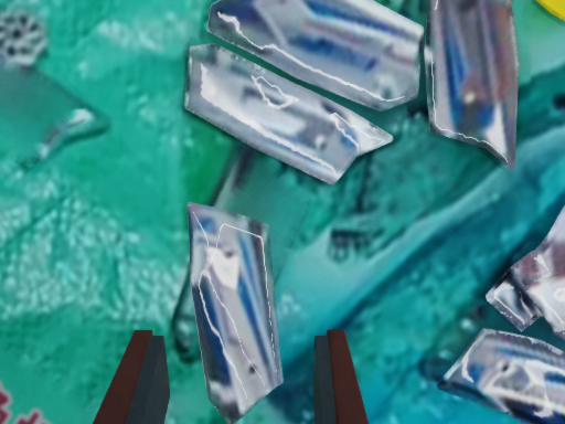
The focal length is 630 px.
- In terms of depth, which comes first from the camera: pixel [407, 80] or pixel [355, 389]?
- Pixel [355, 389] sits closer.
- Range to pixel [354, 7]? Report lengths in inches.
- 7.0 in, roughly.
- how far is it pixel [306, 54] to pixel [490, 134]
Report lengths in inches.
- Around 2.2 in, point to point.
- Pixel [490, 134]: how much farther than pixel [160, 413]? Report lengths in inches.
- Pixel [490, 134] is 1.2 in farther back.
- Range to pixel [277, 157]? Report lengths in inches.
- Approximately 7.0 in.
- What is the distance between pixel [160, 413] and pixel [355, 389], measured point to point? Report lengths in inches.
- It comes to 1.9 in.
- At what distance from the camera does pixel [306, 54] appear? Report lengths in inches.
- Roughly 7.0 in.
